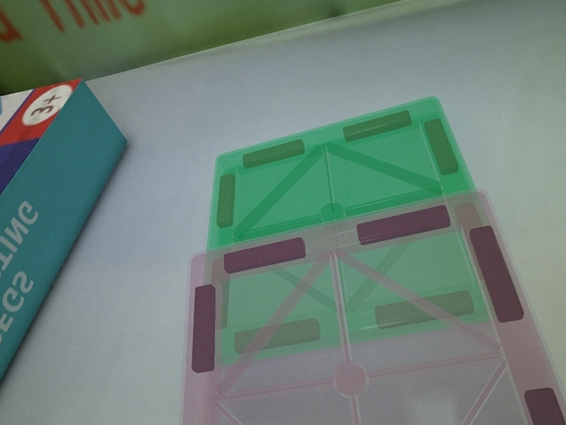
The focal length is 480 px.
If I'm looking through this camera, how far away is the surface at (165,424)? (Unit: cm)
11.4 centimeters

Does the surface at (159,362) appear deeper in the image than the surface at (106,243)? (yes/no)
no

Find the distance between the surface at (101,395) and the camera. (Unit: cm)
12.5 centimeters

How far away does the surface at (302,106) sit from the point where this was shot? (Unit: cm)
18.0 centimeters

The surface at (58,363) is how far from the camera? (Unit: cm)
13.7 centimeters

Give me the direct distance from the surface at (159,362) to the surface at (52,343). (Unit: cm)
4.0 centimeters

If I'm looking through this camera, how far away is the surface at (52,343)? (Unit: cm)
14.2 centimeters

